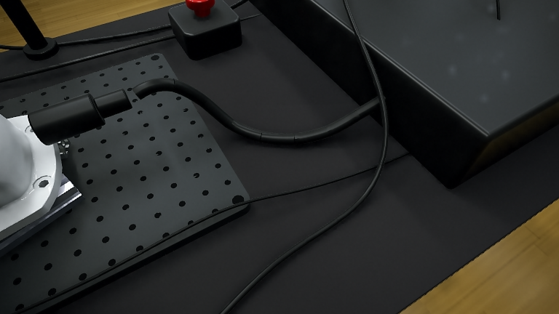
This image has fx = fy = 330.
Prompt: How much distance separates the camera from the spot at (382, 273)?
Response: Around 303 mm.

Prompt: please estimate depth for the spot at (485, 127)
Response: Around 292 mm.

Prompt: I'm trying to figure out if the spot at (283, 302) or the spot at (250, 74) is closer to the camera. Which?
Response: The spot at (283, 302).

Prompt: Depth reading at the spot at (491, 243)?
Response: Around 319 mm.

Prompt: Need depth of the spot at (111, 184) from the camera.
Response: Around 351 mm.

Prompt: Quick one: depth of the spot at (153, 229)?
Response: Around 319 mm.

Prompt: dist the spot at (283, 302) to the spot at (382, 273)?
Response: Around 94 mm.

